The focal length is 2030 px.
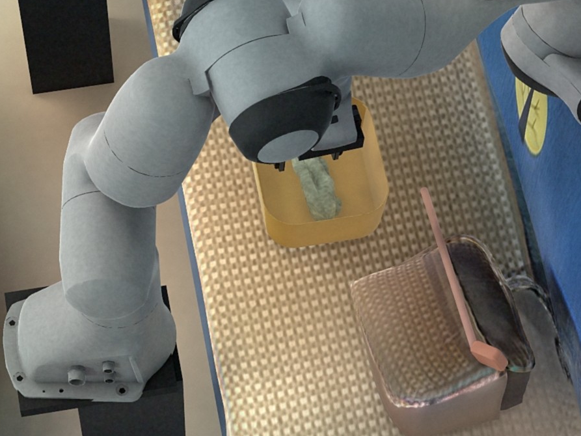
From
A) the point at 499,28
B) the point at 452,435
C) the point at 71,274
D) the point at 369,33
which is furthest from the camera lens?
the point at 499,28

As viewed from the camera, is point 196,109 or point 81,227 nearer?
point 196,109

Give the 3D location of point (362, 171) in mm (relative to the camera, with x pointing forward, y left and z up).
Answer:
(2954, -105, 68)

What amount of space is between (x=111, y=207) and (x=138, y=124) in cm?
20.9

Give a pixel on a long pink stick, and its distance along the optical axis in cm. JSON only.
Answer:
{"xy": [491, 354], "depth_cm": 263.7}

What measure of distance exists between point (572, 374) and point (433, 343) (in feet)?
0.722

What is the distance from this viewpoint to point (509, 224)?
292.6 cm

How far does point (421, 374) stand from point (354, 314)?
0.190 metres

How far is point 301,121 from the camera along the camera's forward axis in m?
2.058

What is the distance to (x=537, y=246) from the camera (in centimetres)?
290.8

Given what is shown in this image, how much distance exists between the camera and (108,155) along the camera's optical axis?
2.172 metres

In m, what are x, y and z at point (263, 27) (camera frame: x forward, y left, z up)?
(2.082, 0.028, 0.196)

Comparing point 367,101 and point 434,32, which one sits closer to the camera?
point 434,32

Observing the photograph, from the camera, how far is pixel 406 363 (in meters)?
2.710

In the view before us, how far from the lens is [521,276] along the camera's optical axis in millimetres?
2885

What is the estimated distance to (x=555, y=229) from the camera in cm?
280.3

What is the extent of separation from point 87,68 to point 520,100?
2.789 feet

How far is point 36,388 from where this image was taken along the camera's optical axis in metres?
2.596
